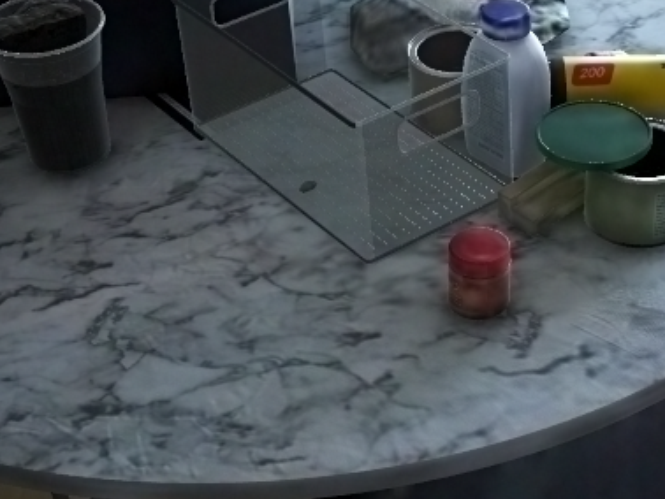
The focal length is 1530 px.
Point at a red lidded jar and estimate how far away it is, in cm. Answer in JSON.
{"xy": [481, 301], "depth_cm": 108.6}
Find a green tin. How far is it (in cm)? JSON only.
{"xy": [611, 216], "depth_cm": 115.2}
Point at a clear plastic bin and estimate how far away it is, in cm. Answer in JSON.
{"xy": [387, 90], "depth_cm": 130.1}
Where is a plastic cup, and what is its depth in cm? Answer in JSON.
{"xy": [58, 50], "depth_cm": 116.2}
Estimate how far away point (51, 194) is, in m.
1.229
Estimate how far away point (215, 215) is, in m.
1.204
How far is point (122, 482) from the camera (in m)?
0.986
